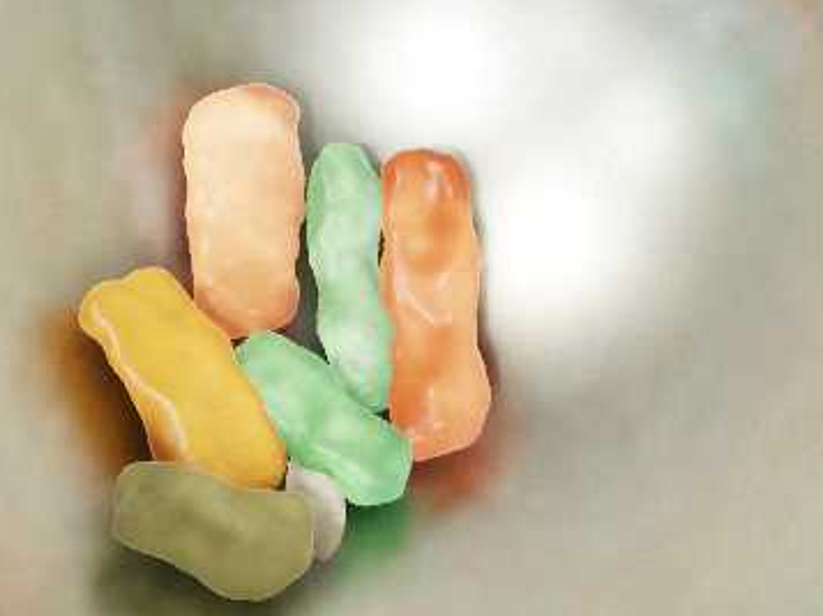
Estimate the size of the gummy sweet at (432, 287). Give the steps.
Actual span: about 3.7 cm
Opposite edges: (425, 147), (442, 454)
Span in pixels = sqrt((442 - 425)^2 + (454 - 147)^2) = 307 px
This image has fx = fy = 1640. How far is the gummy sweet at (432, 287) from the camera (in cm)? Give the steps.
Depth = focal length * actual span / span in pixels = 1640 * 3.7 / 307 = 19.8 cm
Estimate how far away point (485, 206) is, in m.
0.20
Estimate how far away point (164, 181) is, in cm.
20.0
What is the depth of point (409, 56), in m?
0.20
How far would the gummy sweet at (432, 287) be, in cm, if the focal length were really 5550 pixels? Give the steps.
Depth = focal length * actual span / span in pixels = 5550 * 3.7 / 307 = 66.9 cm
